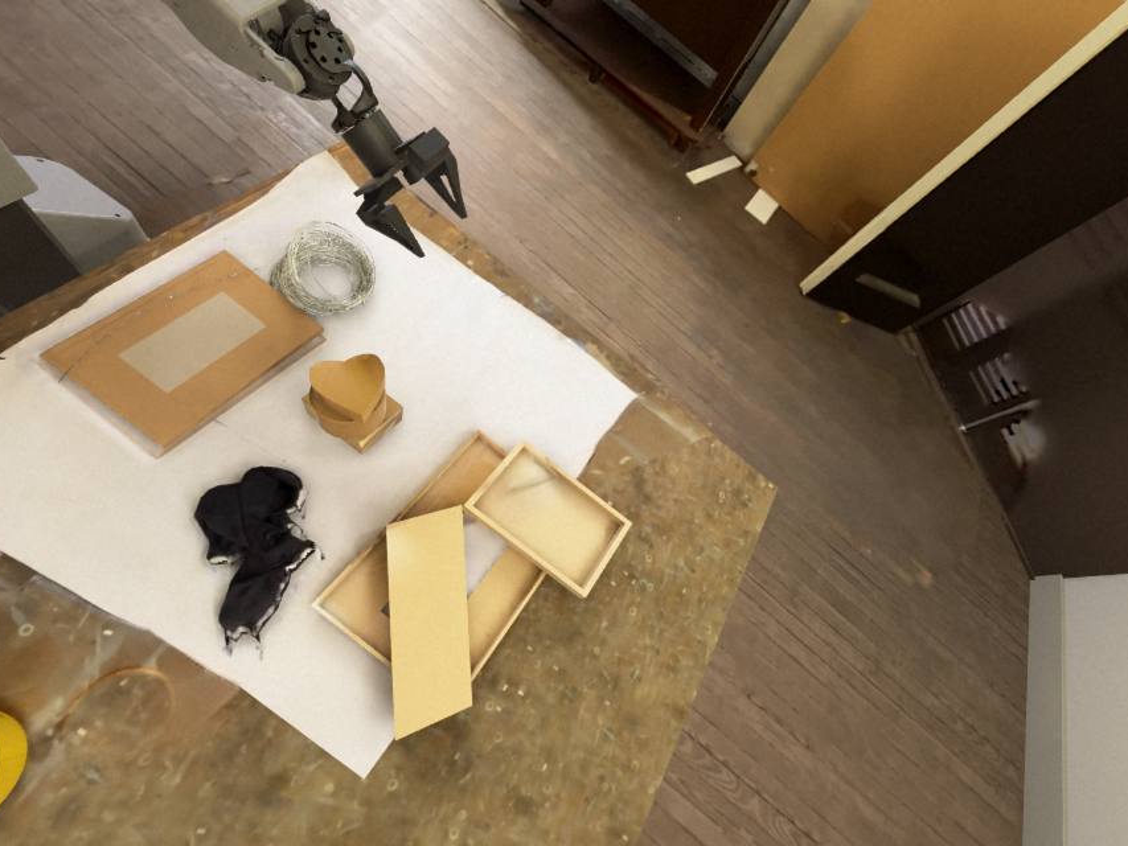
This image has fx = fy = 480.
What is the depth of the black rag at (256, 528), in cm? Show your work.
True size ≈ 16.4 cm
Edges: (243, 474), (276, 611)
Apparent size = √((276 − 243)² + (611 − 474)²) = 141 px
Depth = focal length × true size / apparent size = 480 × 16.4 / 141 = 55.8 cm
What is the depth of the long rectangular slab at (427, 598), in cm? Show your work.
True size ≈ 23.0 cm
Edges: (424, 514), (433, 722)
Apparent size = √((433 − 424)² + (722 − 514)²) = 208 px
Depth = focal length × true size / apparent size = 480 × 23.0 / 208 = 53.1 cm
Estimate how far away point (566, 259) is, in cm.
190.8
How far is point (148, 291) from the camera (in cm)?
62.4
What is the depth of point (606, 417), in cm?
80.5
